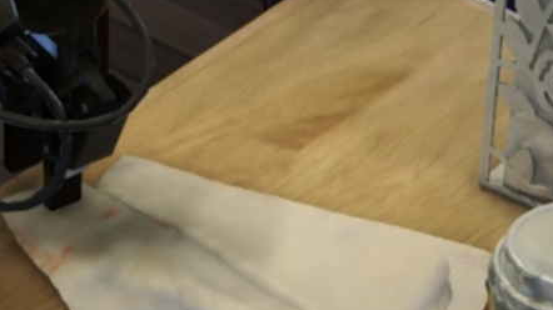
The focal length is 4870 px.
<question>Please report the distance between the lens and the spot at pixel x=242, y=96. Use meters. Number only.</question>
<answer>2.8</answer>
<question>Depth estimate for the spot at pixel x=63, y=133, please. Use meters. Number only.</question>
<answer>2.5</answer>
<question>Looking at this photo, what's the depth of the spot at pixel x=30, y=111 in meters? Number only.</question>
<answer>2.7</answer>
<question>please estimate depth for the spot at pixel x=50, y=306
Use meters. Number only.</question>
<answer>2.6</answer>
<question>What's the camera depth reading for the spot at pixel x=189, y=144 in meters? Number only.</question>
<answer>2.7</answer>
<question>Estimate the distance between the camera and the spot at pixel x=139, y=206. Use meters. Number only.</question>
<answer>2.7</answer>
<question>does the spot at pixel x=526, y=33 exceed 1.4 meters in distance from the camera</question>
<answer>yes</answer>
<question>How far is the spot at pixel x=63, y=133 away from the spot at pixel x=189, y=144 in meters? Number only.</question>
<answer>0.3</answer>
